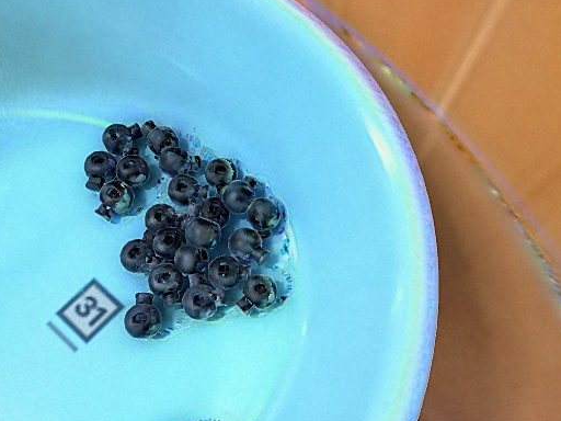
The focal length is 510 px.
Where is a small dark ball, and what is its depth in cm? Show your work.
Pixel: (260, 298)
Opposite edges: (241, 310), (272, 279)
Span in pixels = √((272 - 241)² + (310 - 279)²) = 44 px
Real span ≈ 2.2 cm
Distance = focal length × real span / span in pixels = 510 × 2.2 / 44 = 25.5 cm
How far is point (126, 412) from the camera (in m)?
0.246
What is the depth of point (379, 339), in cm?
19.0
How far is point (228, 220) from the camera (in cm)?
27.8
